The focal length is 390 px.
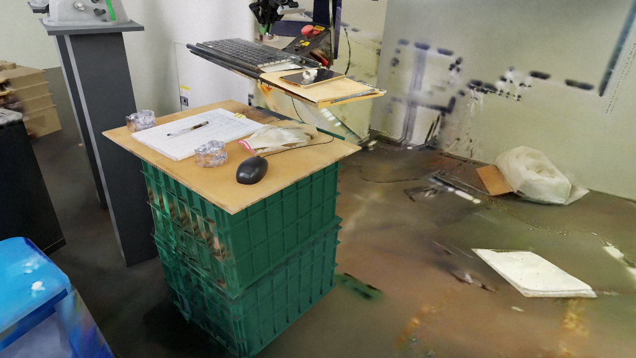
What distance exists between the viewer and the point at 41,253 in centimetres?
84.2

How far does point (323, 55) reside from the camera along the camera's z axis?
4.085 ft

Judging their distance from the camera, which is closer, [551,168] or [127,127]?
[127,127]

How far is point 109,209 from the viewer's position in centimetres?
144.5

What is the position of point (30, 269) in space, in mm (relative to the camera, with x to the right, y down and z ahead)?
(-586, 184, 798)

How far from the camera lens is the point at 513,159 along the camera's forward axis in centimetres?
209.1

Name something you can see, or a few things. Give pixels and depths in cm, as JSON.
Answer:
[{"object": "black keyboard tray", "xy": [233, 64], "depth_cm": 100.8}, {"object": "plastic bag", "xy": [529, 171], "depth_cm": 201.0}, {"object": "flat white slab", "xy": [554, 279], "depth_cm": 151.7}, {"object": "small carton", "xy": [495, 183], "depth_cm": 211.6}, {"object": "black computer mouse", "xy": [249, 176], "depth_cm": 86.9}, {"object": "silver piston", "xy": [149, 122], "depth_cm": 112.4}]

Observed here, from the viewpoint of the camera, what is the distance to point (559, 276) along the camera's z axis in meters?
1.528

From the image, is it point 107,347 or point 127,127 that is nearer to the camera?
point 107,347

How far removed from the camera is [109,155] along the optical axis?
126.6cm

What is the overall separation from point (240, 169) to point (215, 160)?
9.7 cm

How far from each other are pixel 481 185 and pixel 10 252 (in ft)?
6.591

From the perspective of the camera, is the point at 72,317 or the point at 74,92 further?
the point at 74,92

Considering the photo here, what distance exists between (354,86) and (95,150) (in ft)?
2.926

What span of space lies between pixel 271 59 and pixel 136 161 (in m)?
0.623

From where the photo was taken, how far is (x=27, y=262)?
0.815 m

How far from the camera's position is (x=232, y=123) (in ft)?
3.832

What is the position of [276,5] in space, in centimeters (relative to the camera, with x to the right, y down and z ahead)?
(-11.5, -48.1, 109.1)
